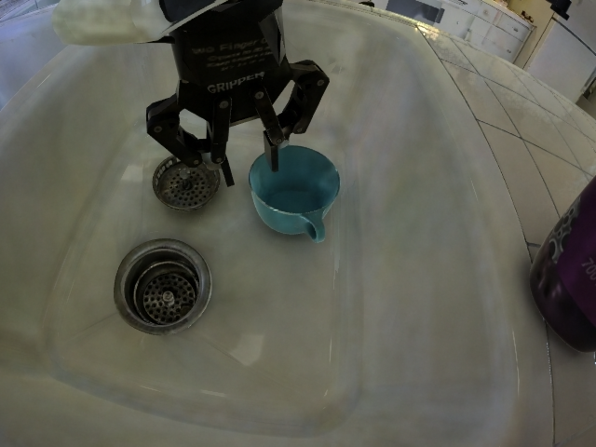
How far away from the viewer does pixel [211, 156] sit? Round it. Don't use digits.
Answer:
Twenty-two centimetres
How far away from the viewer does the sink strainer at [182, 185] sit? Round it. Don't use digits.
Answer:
Thirty-four centimetres
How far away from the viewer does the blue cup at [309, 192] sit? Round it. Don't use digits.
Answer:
Thirty-seven centimetres
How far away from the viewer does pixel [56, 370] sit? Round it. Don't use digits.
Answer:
Twenty centimetres
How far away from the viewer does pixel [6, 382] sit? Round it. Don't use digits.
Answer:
Eleven centimetres
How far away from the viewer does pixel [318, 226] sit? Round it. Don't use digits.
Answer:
Twenty-eight centimetres
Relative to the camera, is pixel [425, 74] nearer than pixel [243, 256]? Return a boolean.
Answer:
True
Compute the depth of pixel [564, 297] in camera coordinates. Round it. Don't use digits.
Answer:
Nine centimetres
